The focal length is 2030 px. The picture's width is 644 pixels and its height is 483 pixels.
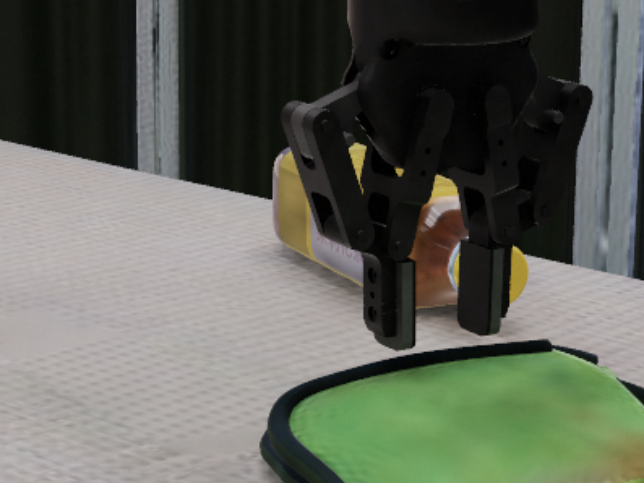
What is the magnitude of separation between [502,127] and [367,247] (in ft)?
0.24

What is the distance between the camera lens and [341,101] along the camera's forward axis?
778 millimetres

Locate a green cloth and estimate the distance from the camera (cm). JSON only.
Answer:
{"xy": [562, 446], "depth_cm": 76.4}

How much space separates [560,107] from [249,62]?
3.079 feet

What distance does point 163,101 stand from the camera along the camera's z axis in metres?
1.83

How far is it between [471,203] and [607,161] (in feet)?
2.15

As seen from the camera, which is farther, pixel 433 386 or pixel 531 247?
pixel 531 247

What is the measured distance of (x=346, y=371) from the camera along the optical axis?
819mm

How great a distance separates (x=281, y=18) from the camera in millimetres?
1707

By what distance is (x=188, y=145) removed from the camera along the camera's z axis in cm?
182.8

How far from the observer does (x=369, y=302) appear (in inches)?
31.99

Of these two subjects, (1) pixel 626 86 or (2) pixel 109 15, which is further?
(2) pixel 109 15

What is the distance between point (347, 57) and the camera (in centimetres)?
165.4

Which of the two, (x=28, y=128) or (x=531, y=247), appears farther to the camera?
(x=28, y=128)

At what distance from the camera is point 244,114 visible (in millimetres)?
1763

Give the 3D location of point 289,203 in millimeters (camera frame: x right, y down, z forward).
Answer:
(-18, -21, 1124)

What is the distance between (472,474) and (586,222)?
0.76 m

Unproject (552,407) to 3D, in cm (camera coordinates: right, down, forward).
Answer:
(9.0, 6.5, 78.8)
